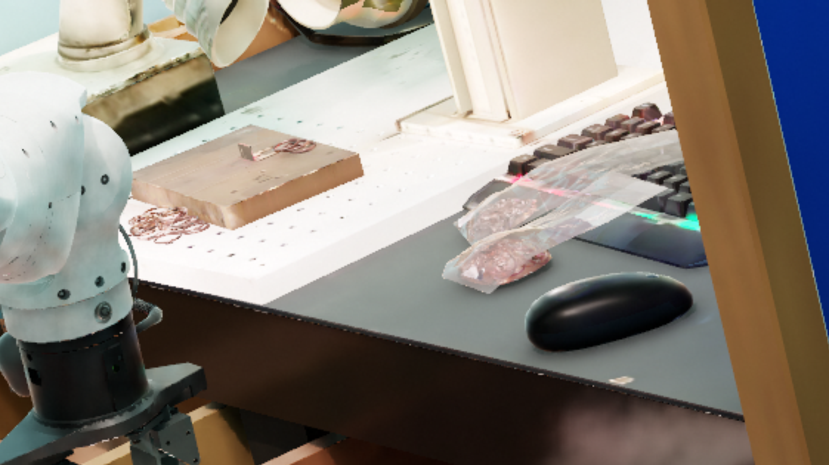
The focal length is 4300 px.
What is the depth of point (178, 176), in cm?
297.1
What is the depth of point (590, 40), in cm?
295.2
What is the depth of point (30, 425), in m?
2.512
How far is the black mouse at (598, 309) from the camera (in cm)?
256.0
